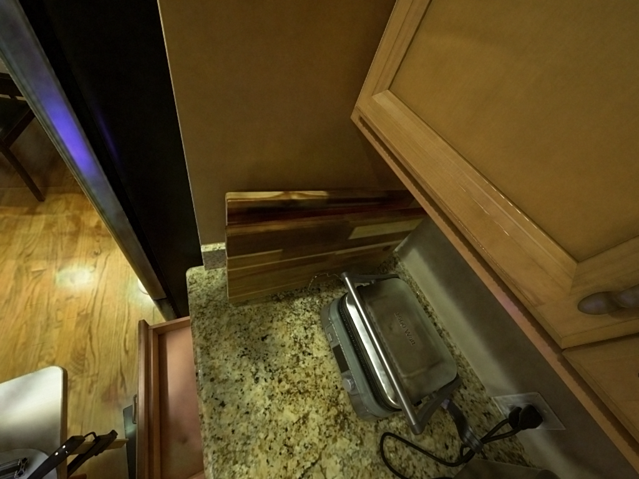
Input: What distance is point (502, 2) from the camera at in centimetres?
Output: Point (502, 2) is at a depth of 21.7 centimeters.
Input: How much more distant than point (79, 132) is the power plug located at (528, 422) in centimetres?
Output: Subtracting the depth of point (79, 132) from that of the power plug located at (528, 422) gives 13.5 centimeters.
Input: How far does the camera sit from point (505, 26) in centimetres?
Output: By my estimate, point (505, 26) is 21.7 centimeters from the camera.
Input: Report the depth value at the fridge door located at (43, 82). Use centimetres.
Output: The distance between the camera and the fridge door located at (43, 82) comes out to 28.5 centimeters.
